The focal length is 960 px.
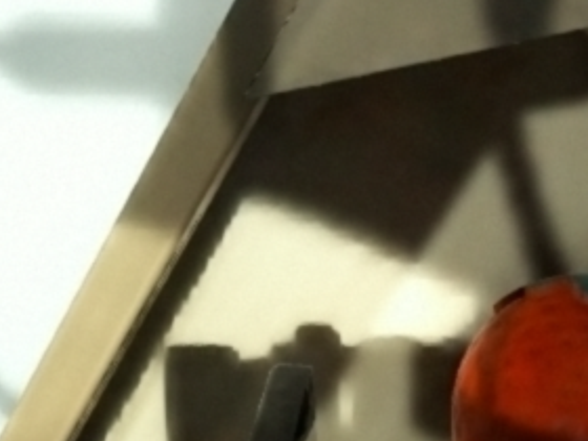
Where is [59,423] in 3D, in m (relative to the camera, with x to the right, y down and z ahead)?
(-0.034, 0.029, 0.139)

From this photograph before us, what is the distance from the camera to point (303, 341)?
0.608 feet

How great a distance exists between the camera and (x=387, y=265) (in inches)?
7.08

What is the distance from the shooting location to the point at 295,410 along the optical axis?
5.45 inches

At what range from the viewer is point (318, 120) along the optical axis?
6.83 inches

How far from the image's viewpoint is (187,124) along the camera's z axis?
0.414 feet

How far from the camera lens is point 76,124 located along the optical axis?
18.3 cm

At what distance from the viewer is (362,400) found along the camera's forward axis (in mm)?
188

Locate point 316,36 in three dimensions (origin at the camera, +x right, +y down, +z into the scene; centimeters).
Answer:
(0.3, -2.3, 12.2)

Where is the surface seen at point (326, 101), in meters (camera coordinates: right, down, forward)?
(0.006, -0.021, 0.173)

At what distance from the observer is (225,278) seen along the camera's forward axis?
0.601 feet

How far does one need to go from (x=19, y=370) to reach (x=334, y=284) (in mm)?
68

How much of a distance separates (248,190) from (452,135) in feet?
0.127

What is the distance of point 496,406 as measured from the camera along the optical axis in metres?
0.151
